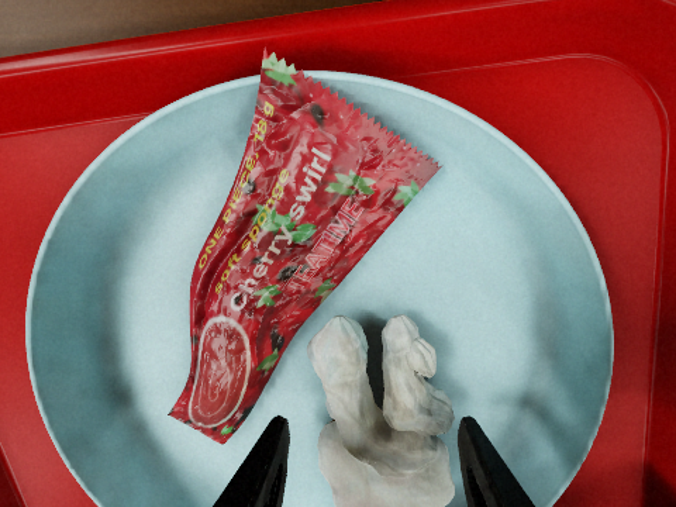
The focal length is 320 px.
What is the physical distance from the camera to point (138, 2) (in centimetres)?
11.1

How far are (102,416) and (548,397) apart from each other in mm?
167

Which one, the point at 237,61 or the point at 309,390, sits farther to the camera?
the point at 309,390

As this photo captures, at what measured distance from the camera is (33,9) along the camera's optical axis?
0.378 ft

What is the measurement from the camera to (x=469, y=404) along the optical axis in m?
0.120

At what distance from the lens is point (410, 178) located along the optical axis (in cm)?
10.0

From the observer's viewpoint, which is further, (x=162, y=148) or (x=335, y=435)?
(x=335, y=435)

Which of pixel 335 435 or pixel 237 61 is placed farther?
pixel 335 435

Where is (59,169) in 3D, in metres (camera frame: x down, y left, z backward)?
(-0.029, 0.094, -0.121)

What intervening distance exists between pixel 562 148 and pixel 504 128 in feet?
0.070

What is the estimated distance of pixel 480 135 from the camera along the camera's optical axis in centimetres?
8.4

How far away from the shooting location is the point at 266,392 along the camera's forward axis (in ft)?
0.420

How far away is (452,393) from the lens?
120 mm

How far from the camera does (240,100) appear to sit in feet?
0.300

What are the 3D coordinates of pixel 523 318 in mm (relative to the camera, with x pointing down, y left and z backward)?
(24, -70, -111)

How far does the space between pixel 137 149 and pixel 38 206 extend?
5.7cm
